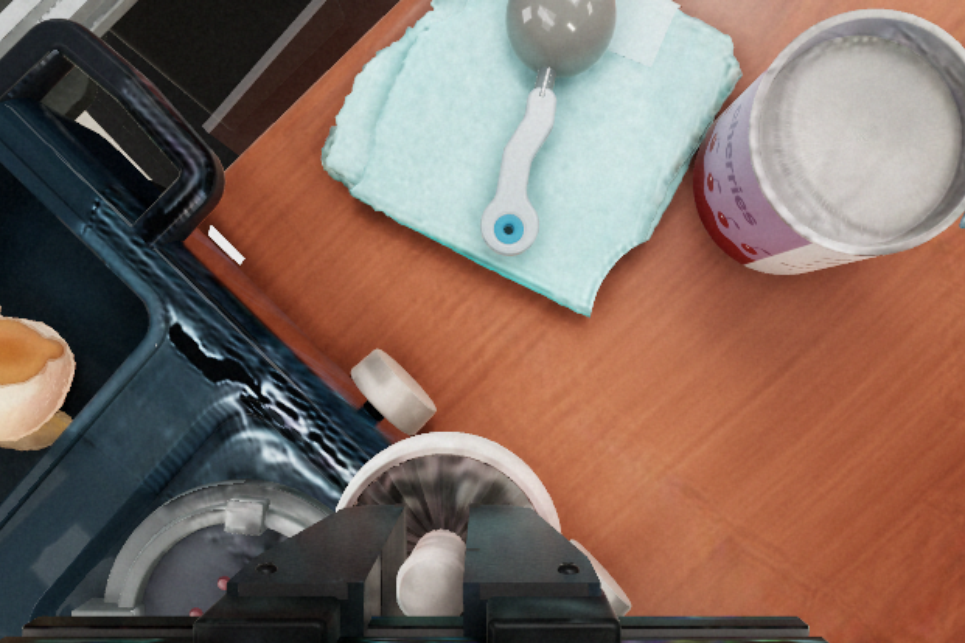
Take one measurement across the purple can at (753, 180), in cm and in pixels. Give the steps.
True size ~ 5.6 cm
Edges: (717, 118), (806, 271)
Size in pixels = sqrt((806 - 717)**2 + (271 - 118)**2) = 177 px
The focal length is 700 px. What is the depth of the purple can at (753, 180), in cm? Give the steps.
Depth = focal length * true size / size in pixels = 700 * 5.6 / 177 = 22.1 cm
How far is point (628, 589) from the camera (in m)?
0.248
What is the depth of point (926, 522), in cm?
24.7
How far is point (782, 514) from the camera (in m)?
0.247
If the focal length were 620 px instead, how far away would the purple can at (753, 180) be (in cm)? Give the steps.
Depth = focal length * true size / size in pixels = 620 * 5.6 / 177 = 19.6 cm
